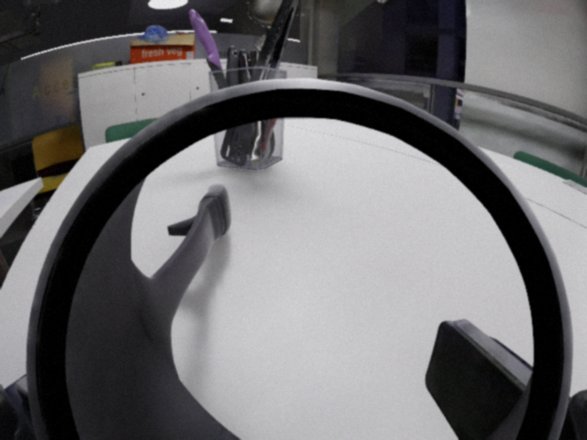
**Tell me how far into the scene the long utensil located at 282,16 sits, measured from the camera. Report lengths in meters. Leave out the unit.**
0.295

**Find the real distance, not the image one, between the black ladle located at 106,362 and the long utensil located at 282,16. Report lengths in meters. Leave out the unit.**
0.416

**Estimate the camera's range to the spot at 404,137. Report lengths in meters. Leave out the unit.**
0.016

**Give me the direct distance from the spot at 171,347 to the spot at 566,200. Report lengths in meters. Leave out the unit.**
0.803

